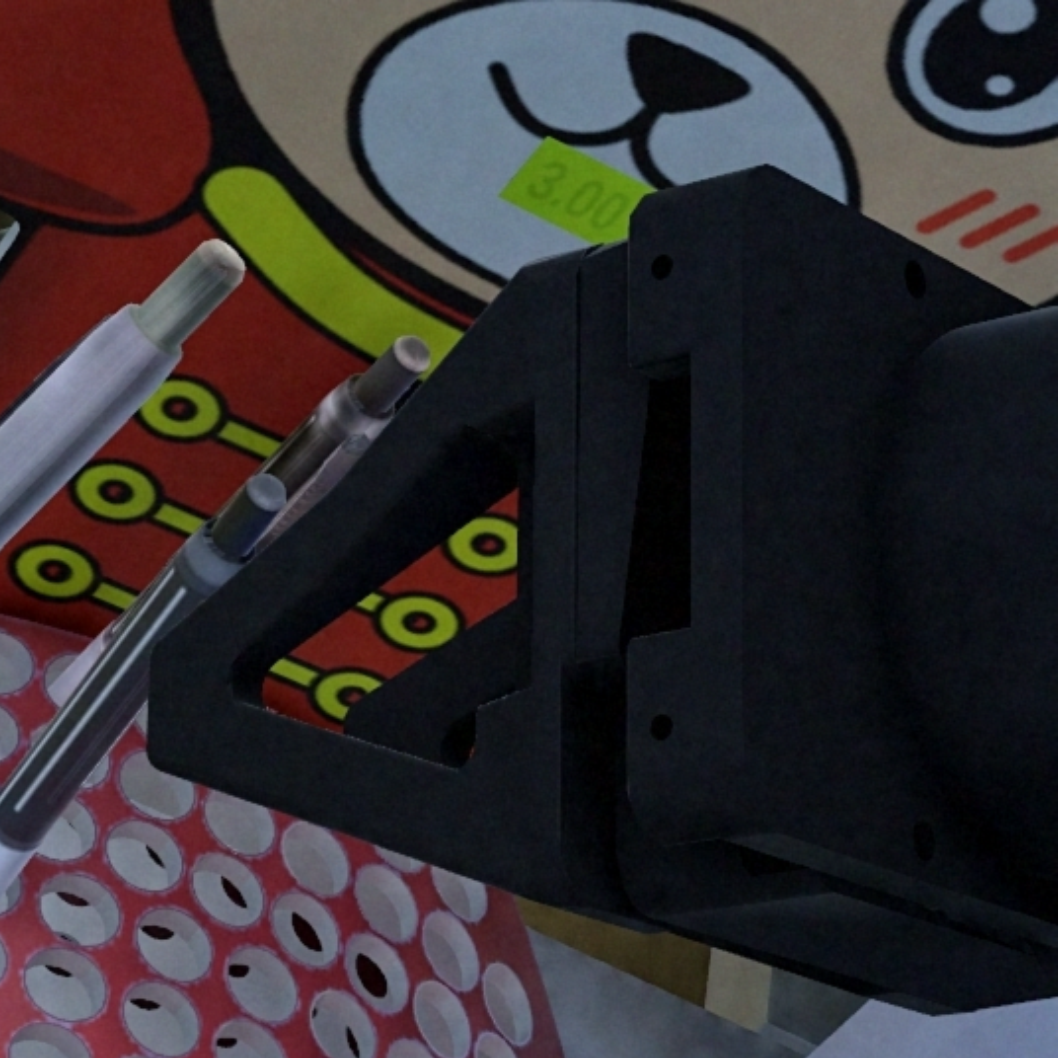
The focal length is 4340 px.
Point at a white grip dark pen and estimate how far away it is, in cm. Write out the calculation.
Location: (231, 549)
Edges: (87, 671), (141, 711)
Apparent span = √((141 - 87)² + (711 - 671)²) = 67 px
True span ≈ 1.0 cm
Depth = focal length · true span / apparent span = 4340 · 1.0 / 67 = 64.8 cm
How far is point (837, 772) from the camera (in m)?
0.41
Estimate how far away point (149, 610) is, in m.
0.63
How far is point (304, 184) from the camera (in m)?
0.64
